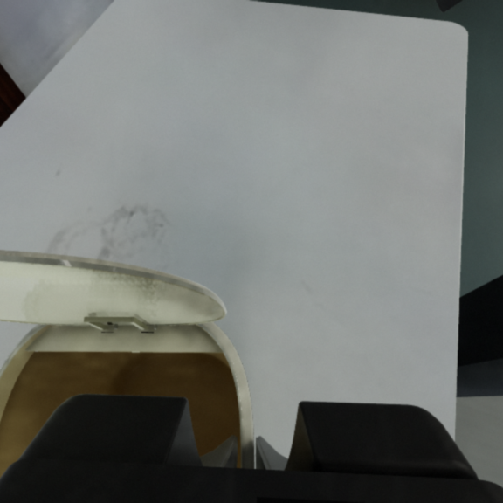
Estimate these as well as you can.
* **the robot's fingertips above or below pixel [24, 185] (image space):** below
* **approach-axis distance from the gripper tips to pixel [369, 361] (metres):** 0.130
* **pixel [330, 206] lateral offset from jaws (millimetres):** right 91
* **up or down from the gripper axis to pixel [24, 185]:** up
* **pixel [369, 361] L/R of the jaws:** right
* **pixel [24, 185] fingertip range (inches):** 16.2
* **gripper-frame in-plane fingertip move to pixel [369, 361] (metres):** right 0.109, then down 0.054
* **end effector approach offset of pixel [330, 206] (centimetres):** 24.9
